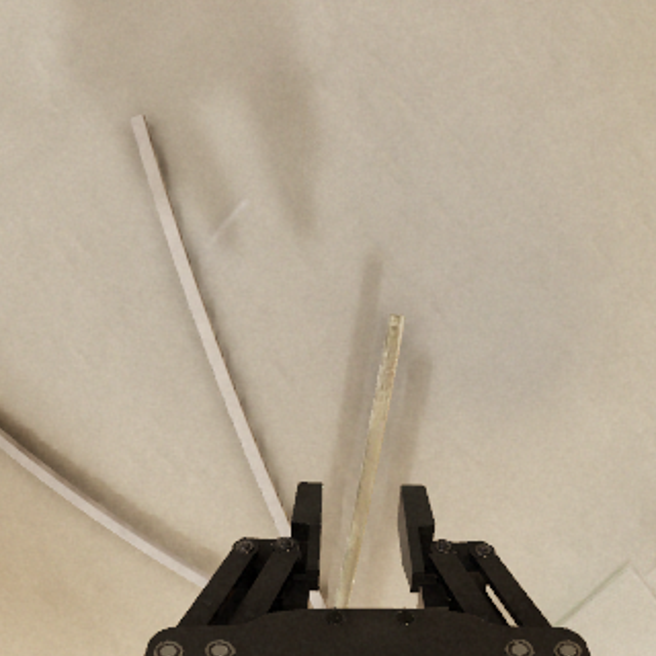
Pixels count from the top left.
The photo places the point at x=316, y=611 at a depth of 12.5 centimetres.
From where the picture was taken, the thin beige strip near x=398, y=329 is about 21.9 centimetres away.
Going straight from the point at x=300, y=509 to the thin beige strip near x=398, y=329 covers 8.0 centimetres.
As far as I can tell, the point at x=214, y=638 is 11.6 centimetres from the camera.
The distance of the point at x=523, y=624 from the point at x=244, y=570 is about 6.7 centimetres.
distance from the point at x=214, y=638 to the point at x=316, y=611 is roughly 2.3 centimetres
